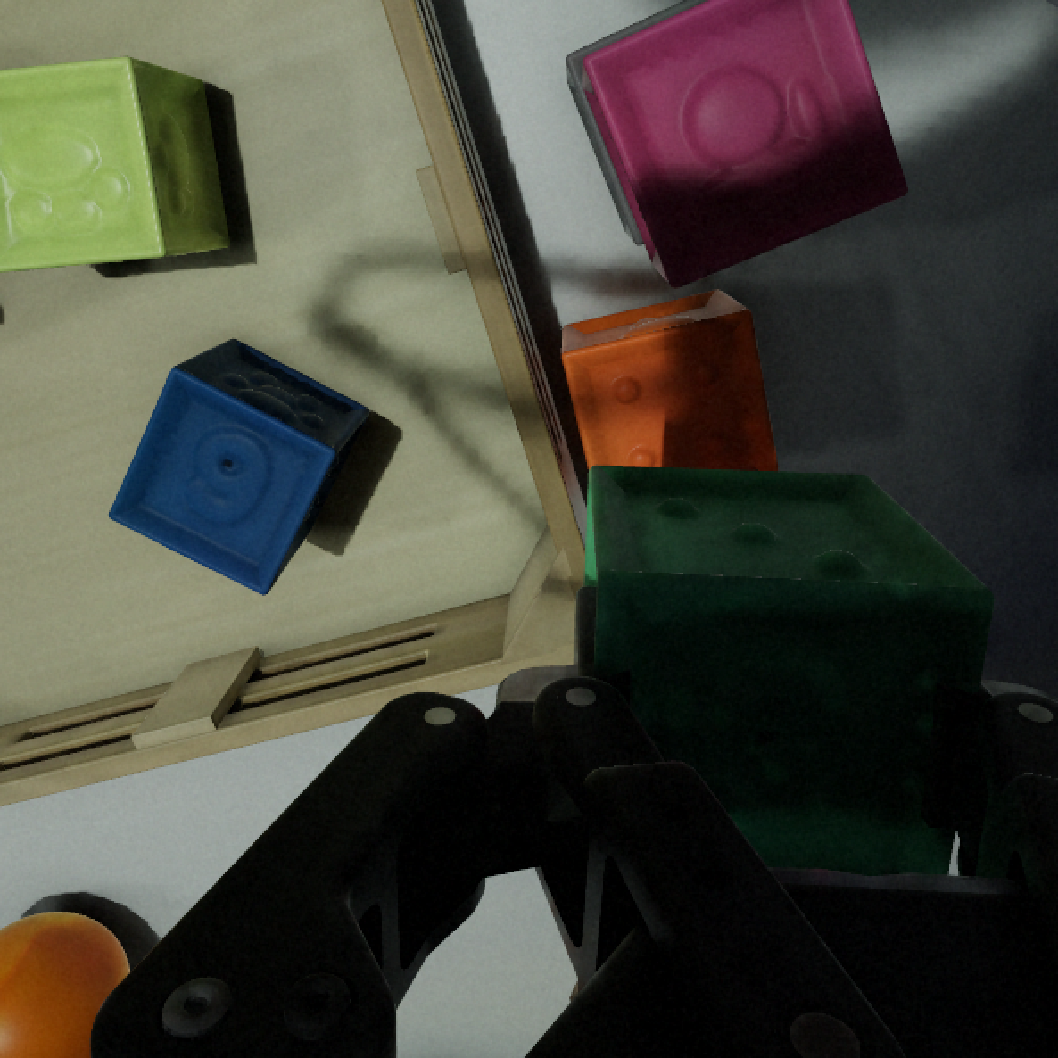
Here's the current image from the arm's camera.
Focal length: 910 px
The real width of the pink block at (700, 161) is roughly 5.5 cm.
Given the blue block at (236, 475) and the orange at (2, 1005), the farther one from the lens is the orange.
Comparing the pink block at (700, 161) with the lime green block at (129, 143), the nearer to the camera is the pink block.
